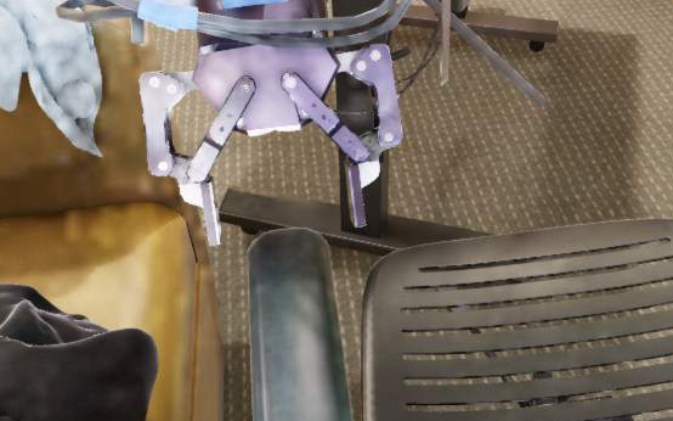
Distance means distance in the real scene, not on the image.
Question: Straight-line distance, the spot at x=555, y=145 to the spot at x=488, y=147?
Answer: ~0.15 metres

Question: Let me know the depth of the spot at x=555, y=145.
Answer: ~1.57 metres

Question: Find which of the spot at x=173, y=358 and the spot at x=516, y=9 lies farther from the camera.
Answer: The spot at x=516, y=9

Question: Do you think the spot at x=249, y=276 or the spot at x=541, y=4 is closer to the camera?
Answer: The spot at x=249, y=276

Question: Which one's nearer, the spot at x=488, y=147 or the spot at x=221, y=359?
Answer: The spot at x=221, y=359

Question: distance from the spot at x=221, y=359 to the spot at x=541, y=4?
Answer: ~1.50 metres

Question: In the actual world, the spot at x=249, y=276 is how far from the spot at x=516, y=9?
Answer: ~1.82 metres

